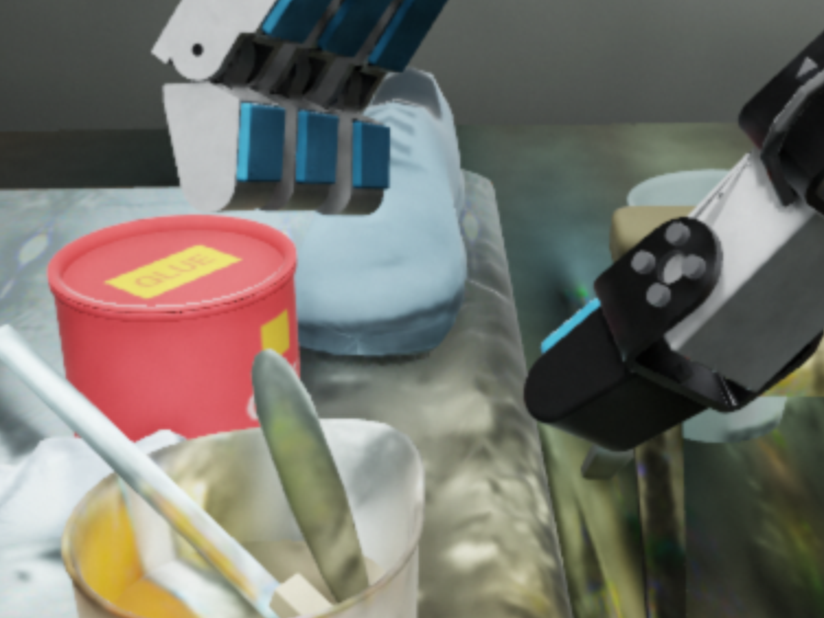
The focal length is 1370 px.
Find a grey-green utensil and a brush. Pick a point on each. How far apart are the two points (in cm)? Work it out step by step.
Grey-green utensil: pixel (310, 472), depth ≈ 36.6 cm
Brush: pixel (79, 408), depth ≈ 37.5 cm
Difference in the image plane ≈ 6.6 cm
Depth difference = 37.5 - 36.6 = 0.9 cm
Total distance = √(difference in the image plane² + depth difference²) = √(6.6² + 0.9²) = 6.7 cm
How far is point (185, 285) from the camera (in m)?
0.581
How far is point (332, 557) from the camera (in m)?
0.359
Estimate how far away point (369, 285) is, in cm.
69.8
